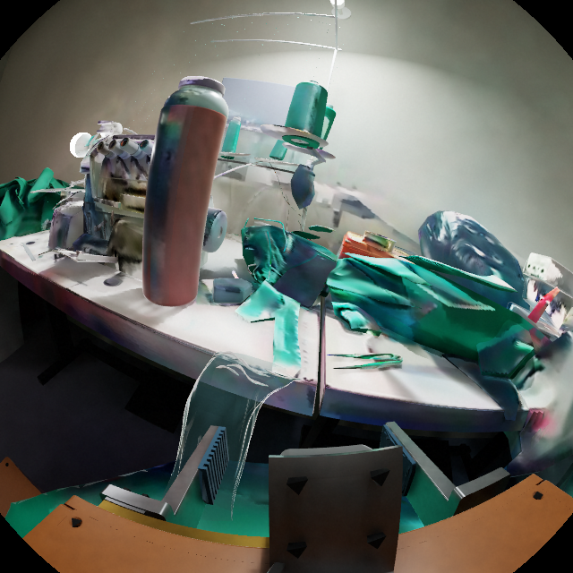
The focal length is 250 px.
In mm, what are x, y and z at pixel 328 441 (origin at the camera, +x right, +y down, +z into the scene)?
(170, 634, 883)

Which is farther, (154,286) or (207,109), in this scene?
(154,286)

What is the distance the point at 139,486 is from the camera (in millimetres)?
203

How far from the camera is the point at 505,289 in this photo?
1.095ft

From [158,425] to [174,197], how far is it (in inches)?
34.87

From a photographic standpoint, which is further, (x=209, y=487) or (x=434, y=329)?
(x=434, y=329)

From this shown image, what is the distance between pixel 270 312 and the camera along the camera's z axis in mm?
353

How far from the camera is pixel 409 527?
211 millimetres

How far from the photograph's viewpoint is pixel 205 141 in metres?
0.238

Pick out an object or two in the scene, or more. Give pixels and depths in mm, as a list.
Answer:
- dark blue-grey pod [303, 200]: 611 mm
- reddish-brown bottle [176, 151]: 228 mm
- green fabric strip [285, 320]: 339 mm

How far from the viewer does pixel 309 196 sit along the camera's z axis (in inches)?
23.90

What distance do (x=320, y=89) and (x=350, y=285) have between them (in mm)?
347

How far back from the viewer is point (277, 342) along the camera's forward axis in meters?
0.291

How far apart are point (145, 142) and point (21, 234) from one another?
0.466 meters

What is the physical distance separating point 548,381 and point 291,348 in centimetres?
46.9

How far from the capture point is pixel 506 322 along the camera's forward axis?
1.108 feet

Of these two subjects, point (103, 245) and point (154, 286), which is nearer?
point (154, 286)

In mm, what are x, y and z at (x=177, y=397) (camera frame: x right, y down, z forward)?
(-440, 447, 886)
